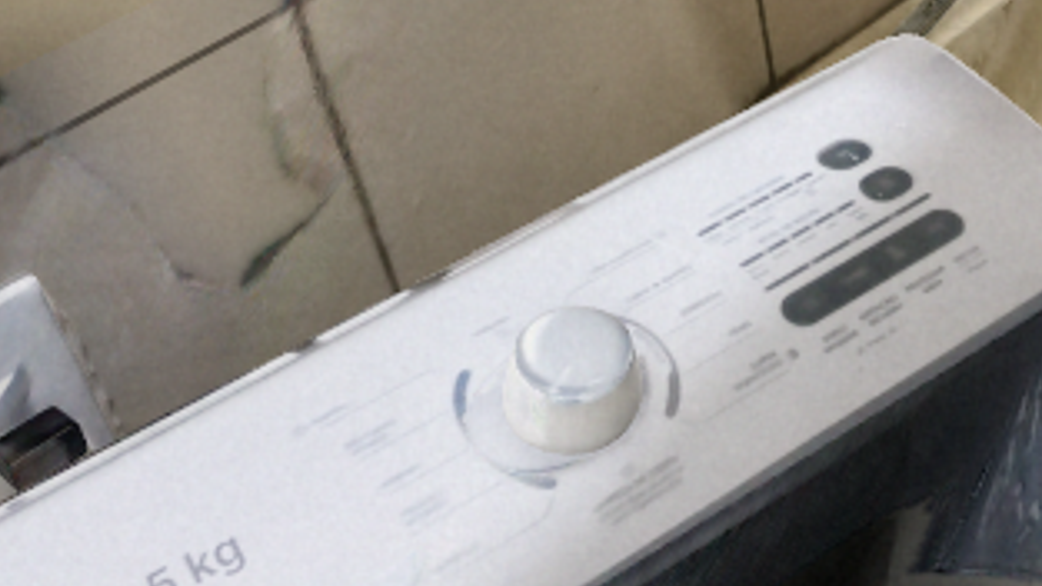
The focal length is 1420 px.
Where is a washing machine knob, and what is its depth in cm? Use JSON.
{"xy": [557, 374], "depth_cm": 56.9}
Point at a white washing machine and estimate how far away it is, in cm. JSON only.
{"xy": [777, 258], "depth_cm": 63.9}
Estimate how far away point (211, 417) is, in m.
0.605
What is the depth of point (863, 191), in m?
0.662
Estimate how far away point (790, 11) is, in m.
0.929
